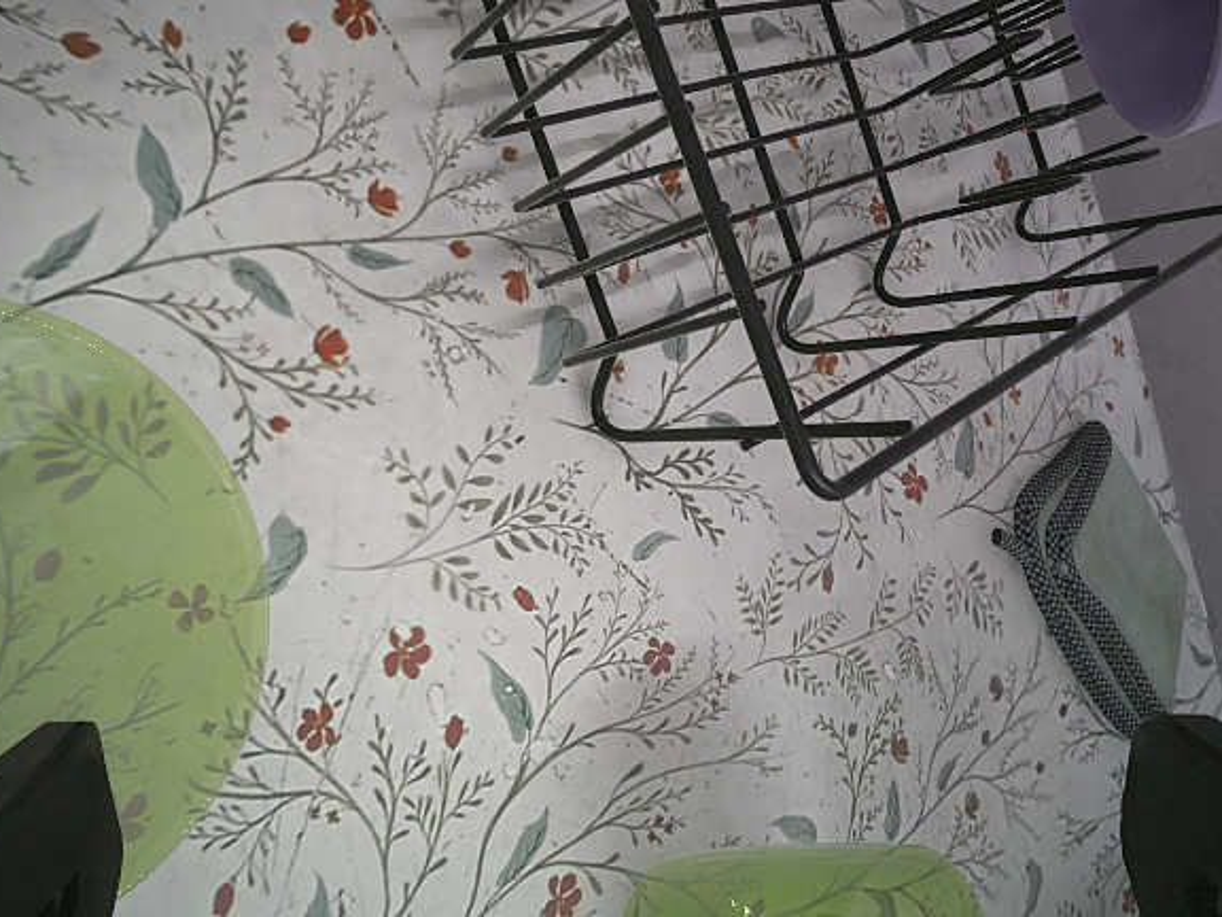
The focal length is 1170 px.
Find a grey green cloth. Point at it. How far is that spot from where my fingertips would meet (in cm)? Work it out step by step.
Where the fingertips would meet: at (630, 789), depth ≈ 10.5 cm
Grey green cloth: at (1106, 557), depth ≈ 59.0 cm
Ahead = object depth - fingertip depth = 59.0 - 10.5 = 48.5 cm
Right of the fingertips ≈ 28.8 cm
Down from the fingertips ≈ 2.0 cm
Straight-line distance = √(ahead² + right² + down²) = √(48.5² + 28.8² + 2.0²) = 56.4 cm
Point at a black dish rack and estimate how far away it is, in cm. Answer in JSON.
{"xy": [749, 304], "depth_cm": 28.3}
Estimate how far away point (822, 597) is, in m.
0.474
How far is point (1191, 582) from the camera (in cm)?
68.6
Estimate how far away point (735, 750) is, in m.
0.429
